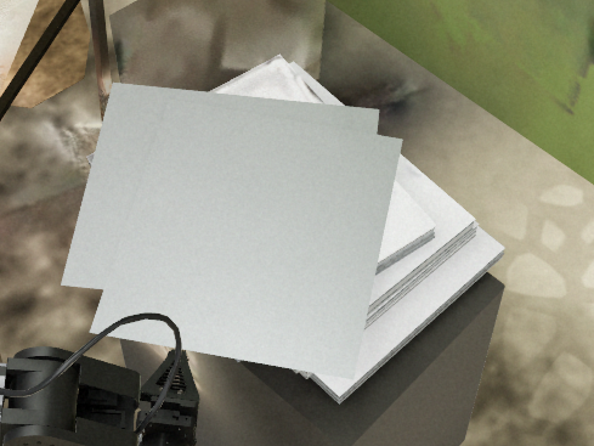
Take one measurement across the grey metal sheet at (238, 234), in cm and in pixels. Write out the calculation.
Real size ~ 32.4 cm
Endpoints: (130, 215), (378, 259)
Size in pixels = sqrt((378 - 130)**2 + (259 - 215)**2) = 252 px
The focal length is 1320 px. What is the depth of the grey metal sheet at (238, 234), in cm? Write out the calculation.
Depth = focal length * real size / size in pixels = 1320 * 32.4 / 252 = 169.7 cm
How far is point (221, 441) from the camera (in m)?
2.01
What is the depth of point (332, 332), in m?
1.61
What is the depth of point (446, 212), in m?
1.77
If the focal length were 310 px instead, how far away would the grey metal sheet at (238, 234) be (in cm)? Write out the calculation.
Depth = focal length * real size / size in pixels = 310 * 32.4 / 252 = 39.9 cm
